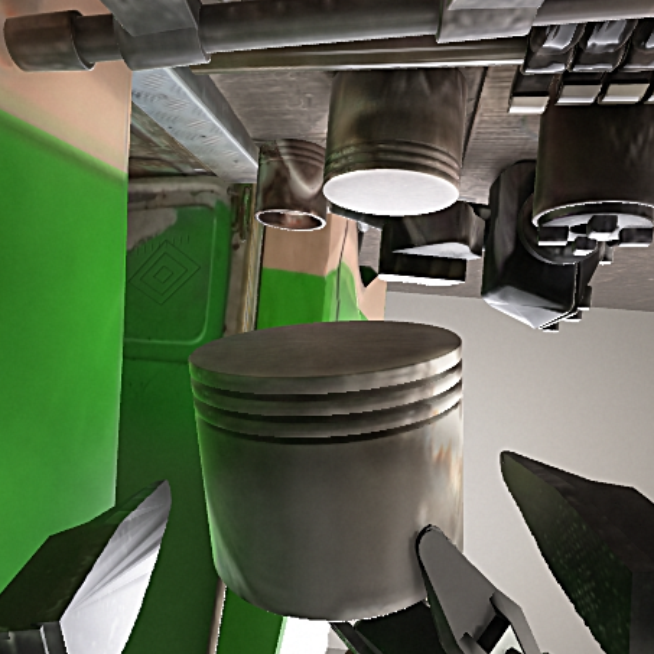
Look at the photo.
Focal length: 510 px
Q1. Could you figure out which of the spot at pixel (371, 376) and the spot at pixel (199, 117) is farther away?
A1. The spot at pixel (199, 117) is further away.

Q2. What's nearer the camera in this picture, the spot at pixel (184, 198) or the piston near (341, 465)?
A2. That's the piston near (341, 465).

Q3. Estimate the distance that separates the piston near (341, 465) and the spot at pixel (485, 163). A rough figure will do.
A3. ~34 cm

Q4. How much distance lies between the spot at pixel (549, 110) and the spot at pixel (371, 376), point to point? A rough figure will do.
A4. Around 24 cm.

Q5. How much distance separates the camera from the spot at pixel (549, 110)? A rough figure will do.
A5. About 29 cm from the camera.

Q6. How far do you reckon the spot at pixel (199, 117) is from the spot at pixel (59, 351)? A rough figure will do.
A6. I get 48 cm.

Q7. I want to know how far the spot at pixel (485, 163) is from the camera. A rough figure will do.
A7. The camera is 40 cm from the spot at pixel (485, 163).

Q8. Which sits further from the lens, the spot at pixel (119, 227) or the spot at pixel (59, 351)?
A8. The spot at pixel (119, 227) is deeper.

